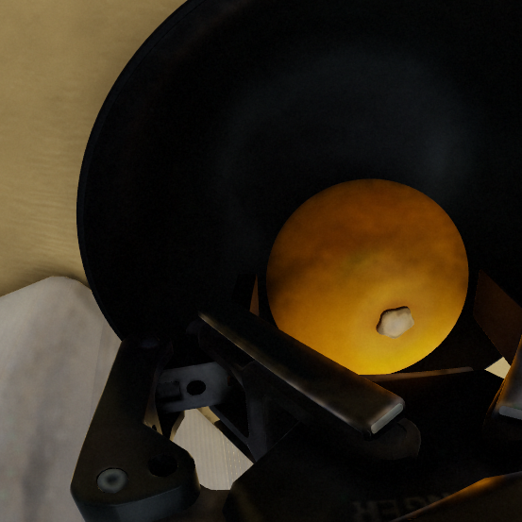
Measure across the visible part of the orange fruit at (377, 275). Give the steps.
Real span ≈ 7.0 cm
Opposite edges: (285, 223), (456, 321)
Span in pixels = √((456 - 285)² + (321 - 223)²) = 197 px
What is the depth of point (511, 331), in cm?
12.8
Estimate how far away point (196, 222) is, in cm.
16.6
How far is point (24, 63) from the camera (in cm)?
13.3
